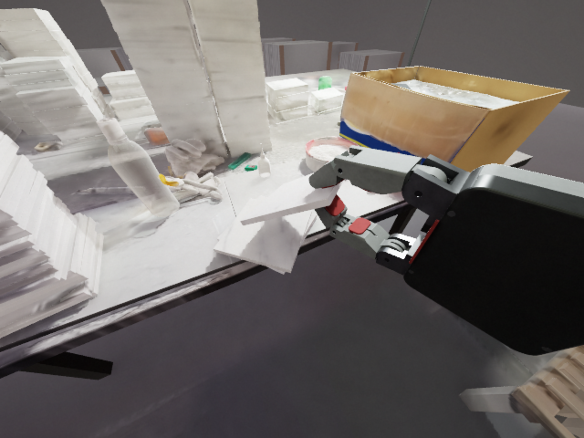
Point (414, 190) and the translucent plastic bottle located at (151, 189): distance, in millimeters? 461 millimetres
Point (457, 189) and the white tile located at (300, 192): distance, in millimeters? 182 millimetres
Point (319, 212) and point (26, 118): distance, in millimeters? 1368 millimetres
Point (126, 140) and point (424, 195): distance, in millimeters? 468 millimetres
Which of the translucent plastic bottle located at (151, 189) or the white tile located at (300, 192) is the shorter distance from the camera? The white tile
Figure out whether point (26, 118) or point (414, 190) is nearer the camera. Point (414, 190)
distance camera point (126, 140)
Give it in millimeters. 343 millimetres
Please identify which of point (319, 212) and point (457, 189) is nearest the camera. Point (457, 189)
